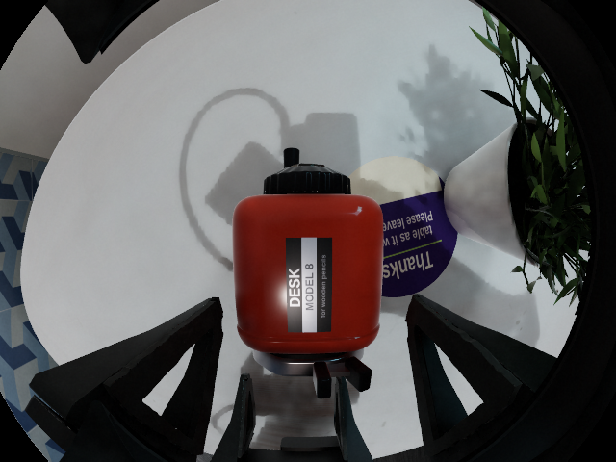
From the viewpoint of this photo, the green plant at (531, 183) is 10.4 centimeters away.
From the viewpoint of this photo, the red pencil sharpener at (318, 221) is 8.2 centimeters away.
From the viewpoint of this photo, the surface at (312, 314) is 8.3 centimeters away.
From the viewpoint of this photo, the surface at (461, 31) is 19.2 centimeters away.
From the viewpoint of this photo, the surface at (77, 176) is 18.9 centimeters away.
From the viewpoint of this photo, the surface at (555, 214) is 6.6 centimeters away.
